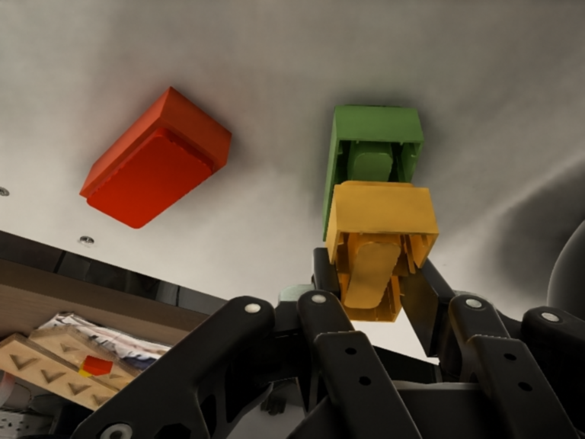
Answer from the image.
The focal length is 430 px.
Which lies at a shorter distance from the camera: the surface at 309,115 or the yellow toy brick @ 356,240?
The yellow toy brick @ 356,240, by the look of it.

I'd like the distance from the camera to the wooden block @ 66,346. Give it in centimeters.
The camera is 55.4 cm from the wooden block @ 66,346.

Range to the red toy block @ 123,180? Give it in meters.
The camera is 0.174 m from the red toy block @ 123,180.

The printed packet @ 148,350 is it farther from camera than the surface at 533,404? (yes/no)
yes

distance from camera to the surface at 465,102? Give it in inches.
I'd estimate 6.6 in.

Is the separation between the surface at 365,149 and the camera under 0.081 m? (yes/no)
no

